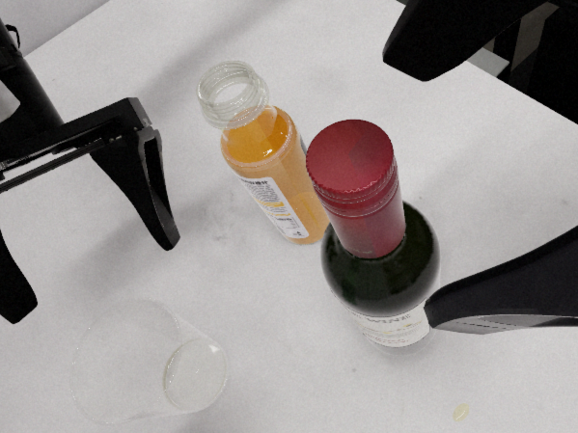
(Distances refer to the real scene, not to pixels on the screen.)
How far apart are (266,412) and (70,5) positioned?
61.5cm

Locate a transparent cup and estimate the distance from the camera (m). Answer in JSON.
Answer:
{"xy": [126, 362], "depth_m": 0.344}

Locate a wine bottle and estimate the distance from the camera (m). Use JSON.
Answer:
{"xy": [377, 255], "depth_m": 0.181}

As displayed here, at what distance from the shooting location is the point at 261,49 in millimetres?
519

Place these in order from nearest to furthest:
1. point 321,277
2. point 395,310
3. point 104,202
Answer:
point 395,310 → point 321,277 → point 104,202

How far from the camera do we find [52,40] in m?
0.645

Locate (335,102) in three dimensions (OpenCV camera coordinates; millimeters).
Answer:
(54, -123, 452)

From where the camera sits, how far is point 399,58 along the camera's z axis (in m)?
0.138

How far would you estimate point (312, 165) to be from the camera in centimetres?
14.2

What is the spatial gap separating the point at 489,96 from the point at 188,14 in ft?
1.348

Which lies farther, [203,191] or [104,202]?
[104,202]

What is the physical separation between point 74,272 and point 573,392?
436 mm

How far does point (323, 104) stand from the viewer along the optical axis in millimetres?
455

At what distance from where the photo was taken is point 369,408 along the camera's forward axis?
1.066 ft

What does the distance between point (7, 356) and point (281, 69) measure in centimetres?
38.3

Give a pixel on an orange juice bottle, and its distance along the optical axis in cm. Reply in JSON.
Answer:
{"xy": [291, 199], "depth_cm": 31.9}

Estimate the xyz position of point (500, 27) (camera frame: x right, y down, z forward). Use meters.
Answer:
(0.068, -0.061, 0.127)

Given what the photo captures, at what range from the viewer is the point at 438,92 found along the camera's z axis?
0.419m

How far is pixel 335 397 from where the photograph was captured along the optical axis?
335 mm
